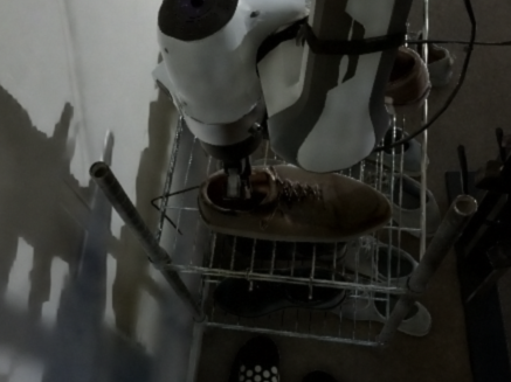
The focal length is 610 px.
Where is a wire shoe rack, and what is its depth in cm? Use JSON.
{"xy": [461, 202], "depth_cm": 60.5}
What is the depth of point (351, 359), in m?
1.368
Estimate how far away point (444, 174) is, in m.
1.481
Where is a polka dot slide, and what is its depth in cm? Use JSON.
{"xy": [260, 360], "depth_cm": 135.1}
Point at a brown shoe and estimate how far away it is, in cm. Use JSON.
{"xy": [310, 205], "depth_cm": 85.0}
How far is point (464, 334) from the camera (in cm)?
135.5
